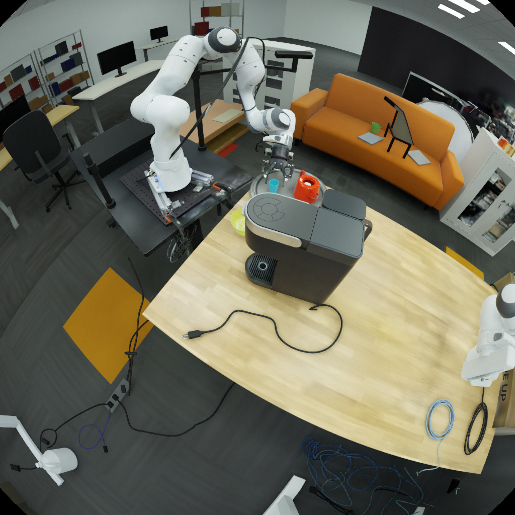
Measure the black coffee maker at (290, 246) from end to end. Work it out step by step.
Physical span: about 27.4 cm
Endpoints: (244, 231), (353, 266)
Apparent span = sqrt((353 - 244)^2 + (266 - 231)^2) = 114 px
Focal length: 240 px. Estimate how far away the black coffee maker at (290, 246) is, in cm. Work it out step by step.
Depth = focal length * physical span / apparent span = 240 * 27.4 / 114 = 57.7 cm
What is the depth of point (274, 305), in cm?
75.4
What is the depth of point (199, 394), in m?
1.206
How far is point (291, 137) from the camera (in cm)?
92.5
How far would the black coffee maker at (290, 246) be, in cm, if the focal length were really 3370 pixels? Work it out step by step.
Depth = focal length * physical span / apparent span = 3370 * 27.4 / 114 = 810.0 cm
